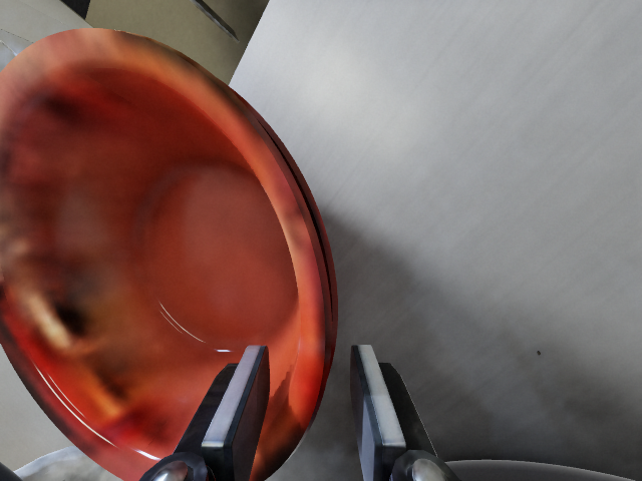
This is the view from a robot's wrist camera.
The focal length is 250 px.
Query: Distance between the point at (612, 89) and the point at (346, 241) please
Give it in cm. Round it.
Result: 11 centimeters.
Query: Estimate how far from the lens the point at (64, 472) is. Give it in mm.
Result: 161 millimeters.
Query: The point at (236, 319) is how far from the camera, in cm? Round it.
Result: 13 centimeters.
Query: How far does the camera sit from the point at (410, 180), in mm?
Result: 108 millimeters.
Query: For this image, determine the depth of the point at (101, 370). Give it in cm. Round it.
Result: 12 centimeters.
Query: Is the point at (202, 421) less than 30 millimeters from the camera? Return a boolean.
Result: False
